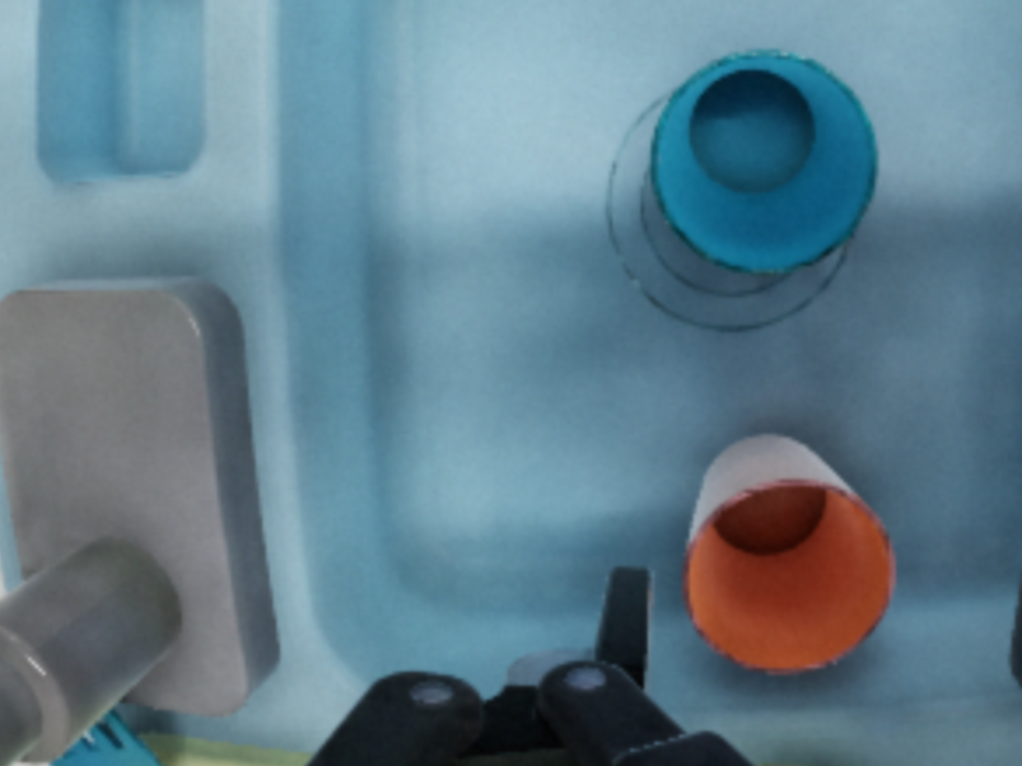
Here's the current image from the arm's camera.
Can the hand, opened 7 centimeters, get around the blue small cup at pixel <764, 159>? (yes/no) yes
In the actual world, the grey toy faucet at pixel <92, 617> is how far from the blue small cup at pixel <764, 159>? 17 centimeters
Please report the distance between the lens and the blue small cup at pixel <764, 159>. 22 centimeters
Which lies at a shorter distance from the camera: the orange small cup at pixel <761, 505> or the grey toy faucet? the grey toy faucet
